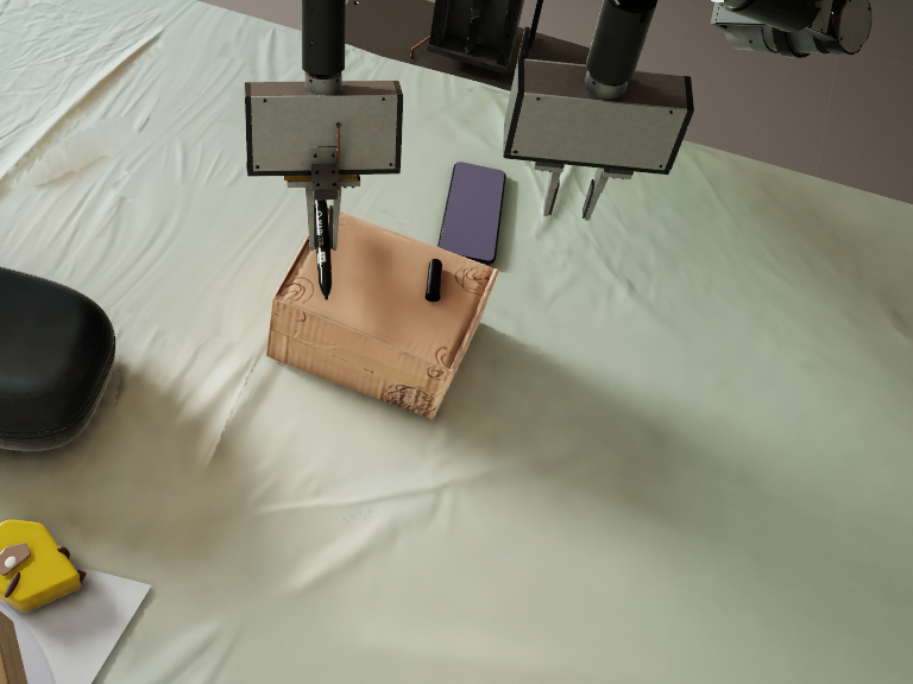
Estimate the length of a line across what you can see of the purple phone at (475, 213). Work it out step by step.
Real size ≈ 6.8 cm
Edges: (444, 207), (500, 218)
Size in pixels = √((500 − 444)² + (218 − 207)²) = 57 px
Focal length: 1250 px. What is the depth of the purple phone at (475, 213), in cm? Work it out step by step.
Distance = focal length × real size ÷ size in pixels = 1250 × 6.8 ÷ 57 = 149.1 cm
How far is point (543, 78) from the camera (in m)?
1.088
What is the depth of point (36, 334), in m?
1.263
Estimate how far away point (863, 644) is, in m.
1.244
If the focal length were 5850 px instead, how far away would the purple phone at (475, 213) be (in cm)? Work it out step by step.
Distance = focal length × real size ÷ size in pixels = 5850 × 6.8 ÷ 57 = 697.9 cm
